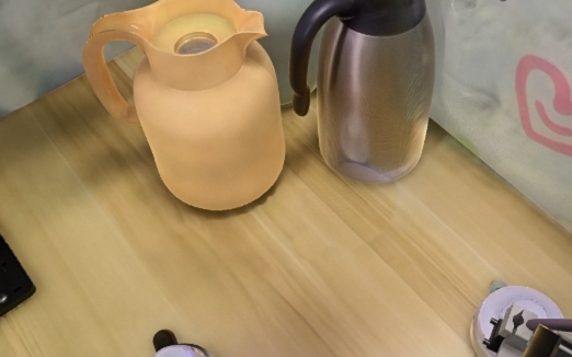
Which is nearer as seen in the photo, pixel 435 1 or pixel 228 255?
pixel 435 1

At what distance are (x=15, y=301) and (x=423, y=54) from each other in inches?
20.06

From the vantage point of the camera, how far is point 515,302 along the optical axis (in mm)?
621

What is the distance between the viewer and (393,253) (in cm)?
73.1

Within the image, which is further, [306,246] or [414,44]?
[306,246]

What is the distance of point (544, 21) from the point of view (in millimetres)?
566

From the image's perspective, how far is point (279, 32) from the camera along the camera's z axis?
74.4 cm

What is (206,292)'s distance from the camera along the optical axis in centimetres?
71.8

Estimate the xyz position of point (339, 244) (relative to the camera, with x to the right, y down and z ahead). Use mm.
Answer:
(61, 76, 742)

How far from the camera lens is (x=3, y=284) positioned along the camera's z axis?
0.725 metres

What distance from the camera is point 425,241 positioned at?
0.737 meters

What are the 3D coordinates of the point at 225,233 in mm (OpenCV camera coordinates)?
(-71, 65, 760)

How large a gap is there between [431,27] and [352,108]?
114 mm

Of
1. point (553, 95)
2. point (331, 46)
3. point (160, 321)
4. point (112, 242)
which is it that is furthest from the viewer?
point (112, 242)

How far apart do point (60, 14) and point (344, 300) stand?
506 mm

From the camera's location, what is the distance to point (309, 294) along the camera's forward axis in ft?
2.326

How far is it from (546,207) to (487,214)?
2.68 inches
